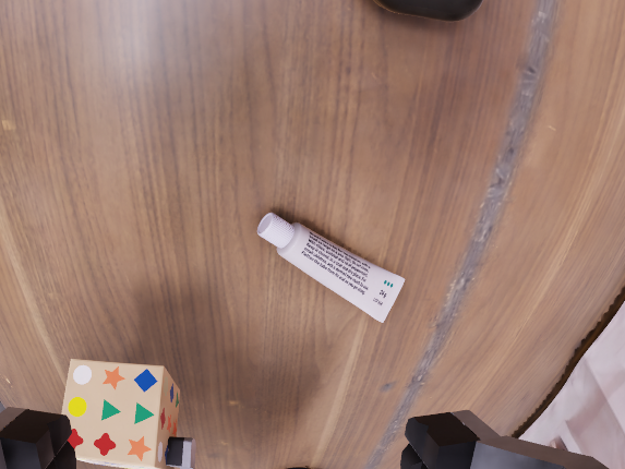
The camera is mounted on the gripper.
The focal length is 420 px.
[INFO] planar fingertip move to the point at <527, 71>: right: 17.6 centimeters; up: 14.7 centimeters
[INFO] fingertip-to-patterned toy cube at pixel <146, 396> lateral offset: left: 5.0 centimeters
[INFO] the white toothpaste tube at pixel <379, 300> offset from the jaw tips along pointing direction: 21.1 centimeters
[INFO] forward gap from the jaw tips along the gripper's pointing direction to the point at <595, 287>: 22.7 centimeters
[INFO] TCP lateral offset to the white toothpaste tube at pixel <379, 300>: right: 10.0 centimeters
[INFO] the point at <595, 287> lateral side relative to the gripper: right
